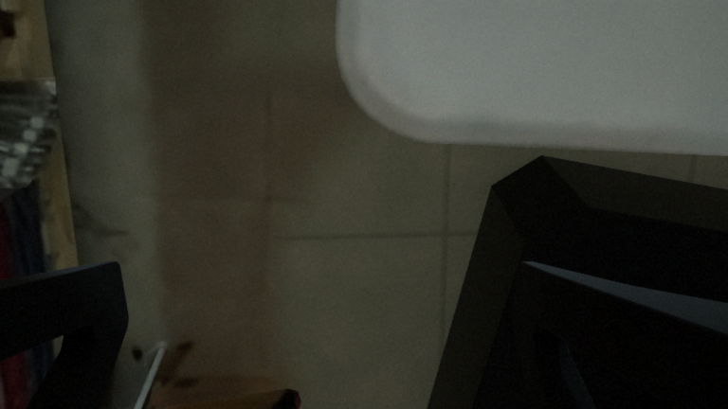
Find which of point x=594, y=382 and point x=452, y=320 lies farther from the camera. point x=452, y=320
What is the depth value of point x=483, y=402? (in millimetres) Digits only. 845
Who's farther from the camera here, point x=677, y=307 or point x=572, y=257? point x=572, y=257
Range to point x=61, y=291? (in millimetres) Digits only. 97
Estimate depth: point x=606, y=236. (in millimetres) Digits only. 750
